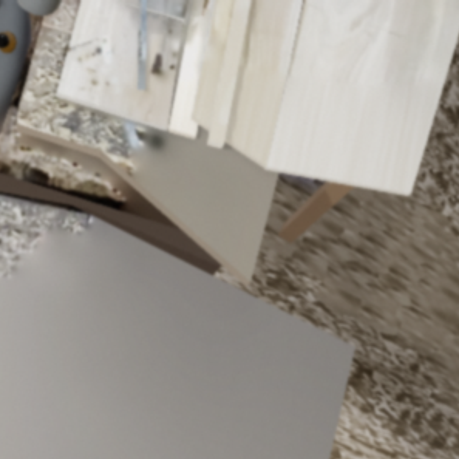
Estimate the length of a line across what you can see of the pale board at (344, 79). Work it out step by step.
Actual span ≈ 39.1 cm
Edges: (289, 67), (438, 101)
Span in pixels = √((438 - 289)² + (101 - 67)²) = 153 px
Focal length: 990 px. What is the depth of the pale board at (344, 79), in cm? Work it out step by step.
Depth = focal length × actual span / span in pixels = 990 × 39.1 / 153 = 253.0 cm
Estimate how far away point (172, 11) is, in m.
2.358
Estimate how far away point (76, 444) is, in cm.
221.9
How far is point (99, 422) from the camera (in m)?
2.239
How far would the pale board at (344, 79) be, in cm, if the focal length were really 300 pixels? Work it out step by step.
Depth = focal length × actual span / span in pixels = 300 × 39.1 / 153 = 76.7 cm
